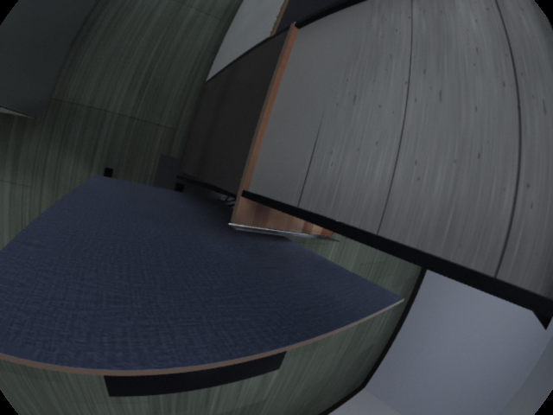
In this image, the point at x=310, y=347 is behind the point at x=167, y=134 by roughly 0.902 meters.
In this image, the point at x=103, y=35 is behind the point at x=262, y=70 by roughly 0.072 meters.
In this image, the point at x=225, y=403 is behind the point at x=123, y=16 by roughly 0.745 meters.
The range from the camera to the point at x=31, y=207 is 0.455 meters.
